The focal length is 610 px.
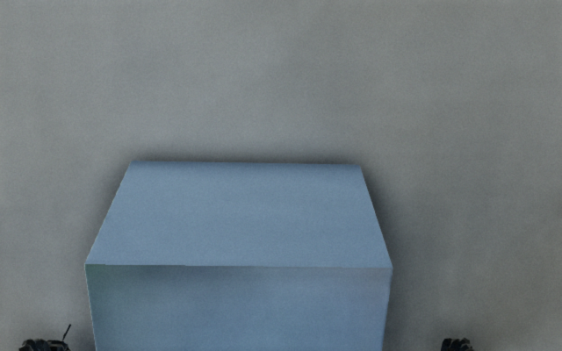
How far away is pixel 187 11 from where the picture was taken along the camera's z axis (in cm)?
7.8

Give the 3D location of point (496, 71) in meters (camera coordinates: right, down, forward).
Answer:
(0.029, -0.014, 0.083)

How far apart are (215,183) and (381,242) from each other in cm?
2.4

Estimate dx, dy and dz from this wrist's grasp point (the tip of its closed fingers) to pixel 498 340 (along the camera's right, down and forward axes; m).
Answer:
(0.041, -0.003, 0.007)

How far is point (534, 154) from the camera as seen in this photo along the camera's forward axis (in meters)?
0.089

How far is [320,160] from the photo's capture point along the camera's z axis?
8.8cm

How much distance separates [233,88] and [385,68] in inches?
0.82

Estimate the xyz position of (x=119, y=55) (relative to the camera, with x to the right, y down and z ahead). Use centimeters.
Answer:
(-2.1, -1.6, 8.1)

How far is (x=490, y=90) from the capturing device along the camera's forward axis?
8.4 centimetres

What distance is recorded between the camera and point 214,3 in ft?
0.256

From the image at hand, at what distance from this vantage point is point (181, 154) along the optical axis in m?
0.087

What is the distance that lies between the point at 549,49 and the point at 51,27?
6.6cm

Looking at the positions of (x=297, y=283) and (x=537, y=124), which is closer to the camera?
(x=297, y=283)

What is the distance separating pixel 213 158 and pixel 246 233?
0.066 ft

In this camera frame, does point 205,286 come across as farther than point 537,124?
No

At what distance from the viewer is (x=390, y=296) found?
10.0 centimetres

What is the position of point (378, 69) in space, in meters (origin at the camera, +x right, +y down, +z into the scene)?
(0.013, -0.014, 0.082)

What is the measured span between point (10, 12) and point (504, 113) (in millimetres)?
68

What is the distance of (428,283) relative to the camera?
0.324ft

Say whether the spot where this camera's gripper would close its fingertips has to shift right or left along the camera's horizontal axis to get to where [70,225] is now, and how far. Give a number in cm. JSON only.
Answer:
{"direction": "left", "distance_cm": 2.8}

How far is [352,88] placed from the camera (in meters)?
0.084

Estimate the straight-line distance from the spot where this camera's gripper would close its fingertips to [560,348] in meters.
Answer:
0.053
